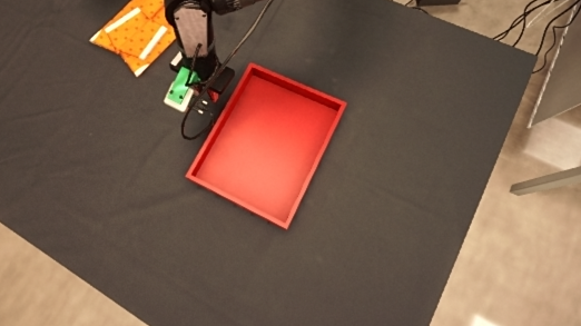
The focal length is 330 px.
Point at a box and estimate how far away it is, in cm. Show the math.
Position in the image: (289, 145)
Endpoints: (236, 203), (296, 82)
Size in pixels = √((296 - 236)² + (203 - 82)²) = 135 px
True size ≈ 28.9 cm
Depth = focal length × true size / size in pixels = 330 × 28.9 / 135 = 70.6 cm
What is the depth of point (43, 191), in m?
0.724
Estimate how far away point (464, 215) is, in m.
0.646
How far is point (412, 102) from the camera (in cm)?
72.1
